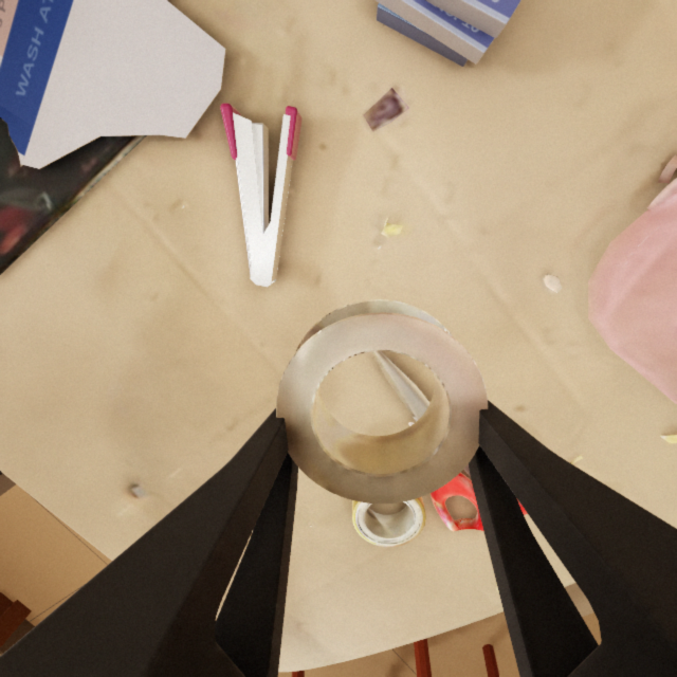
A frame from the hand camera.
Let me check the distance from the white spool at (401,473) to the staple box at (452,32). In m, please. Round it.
I'd say 0.20 m.
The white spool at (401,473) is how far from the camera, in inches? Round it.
4 in or so.
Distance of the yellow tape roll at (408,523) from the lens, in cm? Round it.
Depth: 27 cm.
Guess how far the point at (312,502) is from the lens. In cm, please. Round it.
The point at (312,502) sits about 29 cm away.
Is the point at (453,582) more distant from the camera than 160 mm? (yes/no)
Yes.
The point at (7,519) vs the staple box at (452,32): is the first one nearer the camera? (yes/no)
No.
